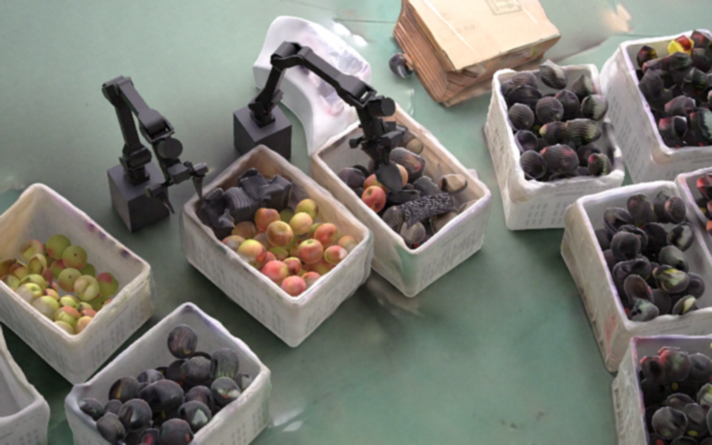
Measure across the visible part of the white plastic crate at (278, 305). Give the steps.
Physical size ≈ 54.4 cm
Edges: (211, 182), (341, 303)
Size in pixels = √((341 - 211)² + (303 - 182)²) = 178 px
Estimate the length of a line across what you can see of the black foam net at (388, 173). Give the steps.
Physical size ≈ 11.6 cm
Edges: (375, 160), (402, 187)
Size in pixels = √((402 - 375)² + (187 - 160)²) = 38 px
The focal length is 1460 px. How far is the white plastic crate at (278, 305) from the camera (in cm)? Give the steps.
Depth = focal length × physical size / size in pixels = 1460 × 54.4 / 178 = 446.2 cm
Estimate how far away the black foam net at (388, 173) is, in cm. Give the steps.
Depth = focal length × physical size / size in pixels = 1460 × 11.6 / 38 = 445.7 cm
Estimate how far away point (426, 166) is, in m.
4.72
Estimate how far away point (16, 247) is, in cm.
452.0
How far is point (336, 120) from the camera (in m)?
4.84
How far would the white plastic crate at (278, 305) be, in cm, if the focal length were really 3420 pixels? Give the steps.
Depth = focal length × physical size / size in pixels = 3420 × 54.4 / 178 = 1045.2 cm
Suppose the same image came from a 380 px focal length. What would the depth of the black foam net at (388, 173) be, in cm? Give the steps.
Depth = focal length × physical size / size in pixels = 380 × 11.6 / 38 = 116.0 cm
